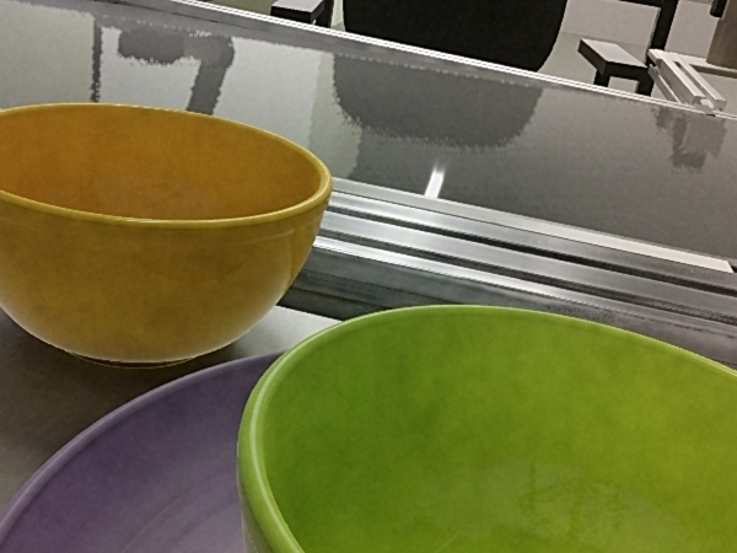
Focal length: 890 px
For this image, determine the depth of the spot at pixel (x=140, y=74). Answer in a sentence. That's 24.0 inches.
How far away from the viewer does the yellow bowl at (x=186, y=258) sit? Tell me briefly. Depth: 8.6 inches.
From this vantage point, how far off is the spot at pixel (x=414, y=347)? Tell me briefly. About 7.1 inches from the camera.
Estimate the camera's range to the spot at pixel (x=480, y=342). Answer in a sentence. Its depth is about 7.3 inches.
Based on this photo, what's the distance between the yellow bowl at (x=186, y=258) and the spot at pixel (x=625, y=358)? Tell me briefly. Close to 4.2 inches.
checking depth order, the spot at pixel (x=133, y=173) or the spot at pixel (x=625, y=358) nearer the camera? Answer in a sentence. The spot at pixel (x=625, y=358) is the nearer one.
